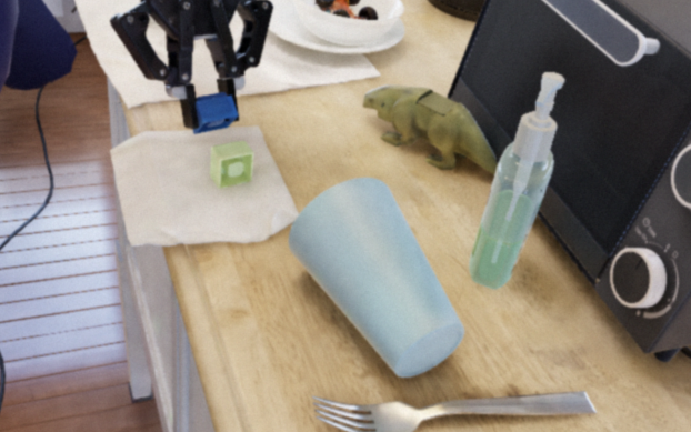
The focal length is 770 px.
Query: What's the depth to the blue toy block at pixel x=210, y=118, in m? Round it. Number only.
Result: 0.65
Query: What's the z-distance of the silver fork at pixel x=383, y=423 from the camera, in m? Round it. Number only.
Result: 0.50
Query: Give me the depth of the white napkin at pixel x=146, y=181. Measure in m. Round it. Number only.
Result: 0.66
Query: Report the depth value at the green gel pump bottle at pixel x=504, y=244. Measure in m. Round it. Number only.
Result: 0.59
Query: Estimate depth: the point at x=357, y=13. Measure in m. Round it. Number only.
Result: 0.96
